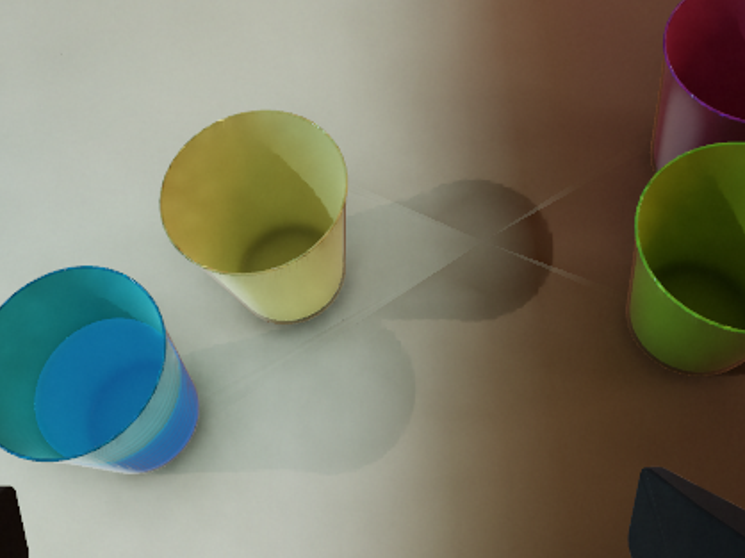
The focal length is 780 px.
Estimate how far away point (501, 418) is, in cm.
34.3
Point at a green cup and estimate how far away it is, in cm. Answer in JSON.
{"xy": [731, 227], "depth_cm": 32.7}
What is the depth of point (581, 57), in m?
0.42
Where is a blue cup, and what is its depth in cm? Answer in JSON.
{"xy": [123, 377], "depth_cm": 32.7}
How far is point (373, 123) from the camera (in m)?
0.42
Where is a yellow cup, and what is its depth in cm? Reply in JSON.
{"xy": [237, 200], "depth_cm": 36.6}
